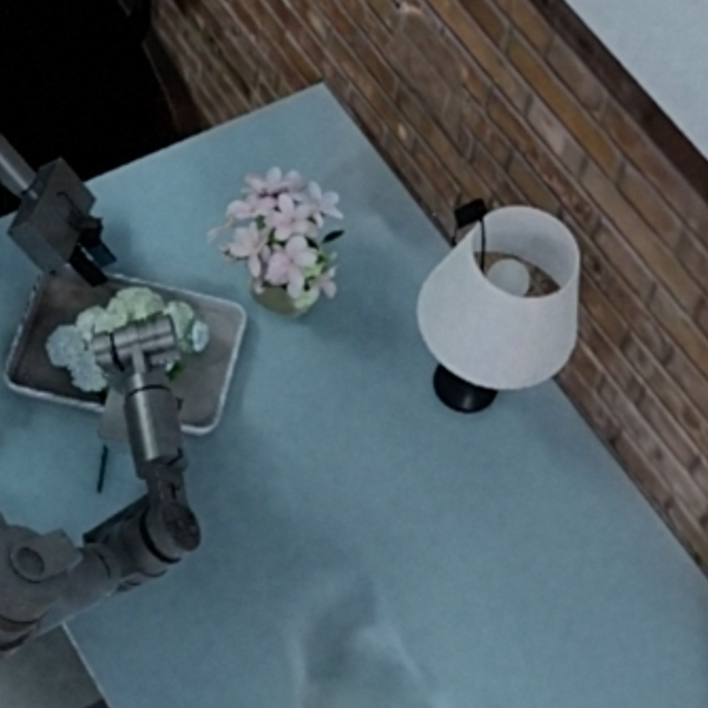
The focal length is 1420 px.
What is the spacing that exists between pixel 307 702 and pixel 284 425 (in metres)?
0.402

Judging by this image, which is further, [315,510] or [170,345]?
[315,510]

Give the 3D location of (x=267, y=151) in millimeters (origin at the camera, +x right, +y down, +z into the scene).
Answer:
(-139, -326, 2286)

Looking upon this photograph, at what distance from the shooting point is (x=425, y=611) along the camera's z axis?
1932 mm

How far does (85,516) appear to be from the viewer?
1936 millimetres

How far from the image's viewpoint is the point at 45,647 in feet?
7.100

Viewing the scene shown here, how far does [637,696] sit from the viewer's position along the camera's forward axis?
1.912m

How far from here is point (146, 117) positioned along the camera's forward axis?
2.648 m

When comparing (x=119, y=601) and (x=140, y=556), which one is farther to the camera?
(x=119, y=601)

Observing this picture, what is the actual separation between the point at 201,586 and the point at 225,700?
0.158 m

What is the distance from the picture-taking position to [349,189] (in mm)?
2269

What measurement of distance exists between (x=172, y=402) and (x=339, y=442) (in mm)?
445

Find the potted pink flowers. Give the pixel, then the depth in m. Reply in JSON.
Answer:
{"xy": [288, 284], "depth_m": 2.029}

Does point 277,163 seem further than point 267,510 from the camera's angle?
Yes

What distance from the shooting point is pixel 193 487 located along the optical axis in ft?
6.492

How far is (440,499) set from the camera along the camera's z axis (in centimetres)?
201.9

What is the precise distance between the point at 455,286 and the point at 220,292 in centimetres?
45.1

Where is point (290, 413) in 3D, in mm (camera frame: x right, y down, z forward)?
(-92, 85, 2056)
